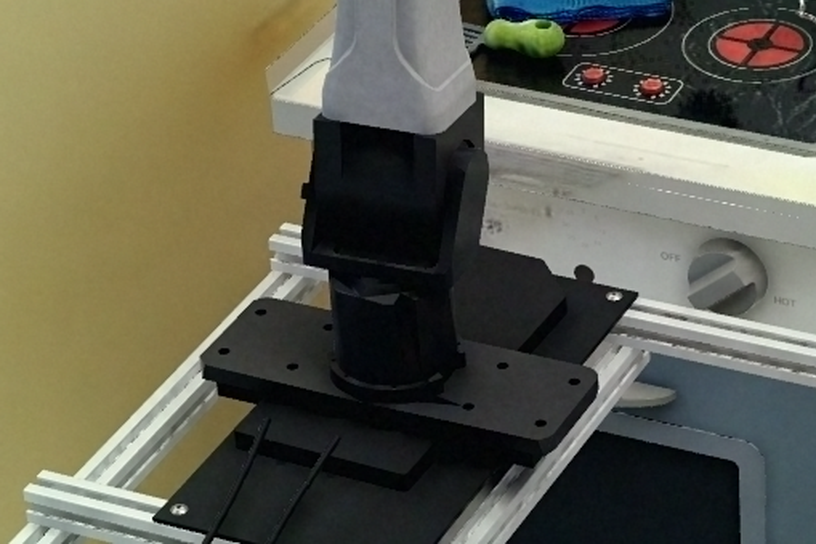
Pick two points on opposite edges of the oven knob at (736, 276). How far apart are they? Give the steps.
True size ≈ 4.6 cm
Endpoints: (688, 276), (767, 276)
Apparent size = 767 - 688 = 79 px
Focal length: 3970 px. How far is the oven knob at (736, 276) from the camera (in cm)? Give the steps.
Distance = focal length · true size / apparent size = 3970 · 4.6 / 79 = 231.2 cm
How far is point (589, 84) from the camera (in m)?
2.296
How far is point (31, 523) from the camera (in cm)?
200.1
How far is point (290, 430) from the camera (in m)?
2.000
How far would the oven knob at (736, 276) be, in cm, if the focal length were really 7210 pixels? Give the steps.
Distance = focal length · true size / apparent size = 7210 · 4.6 / 79 = 419.8 cm
